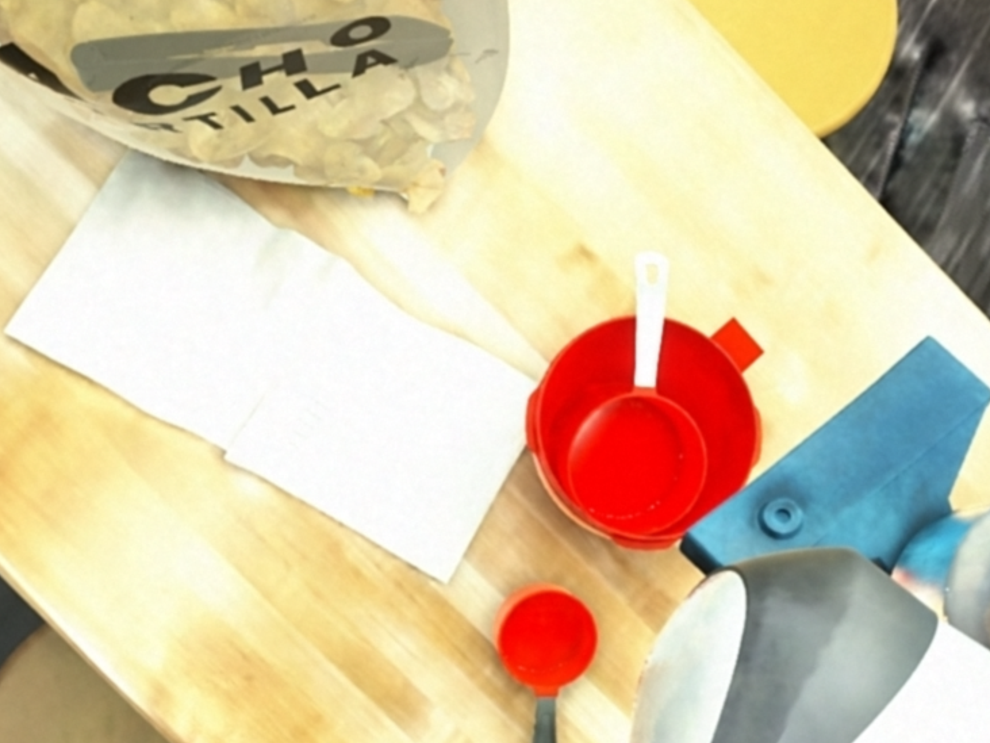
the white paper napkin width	149 mm
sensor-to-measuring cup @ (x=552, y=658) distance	760 mm
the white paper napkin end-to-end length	309 mm
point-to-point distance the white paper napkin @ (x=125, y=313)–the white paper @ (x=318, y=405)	131 mm
